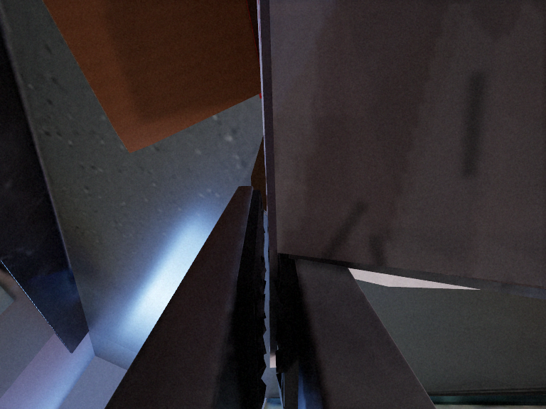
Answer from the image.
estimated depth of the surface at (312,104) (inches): 1
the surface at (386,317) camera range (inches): 24
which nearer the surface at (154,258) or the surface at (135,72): surface at (135,72)
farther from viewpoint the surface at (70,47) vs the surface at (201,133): surface at (201,133)
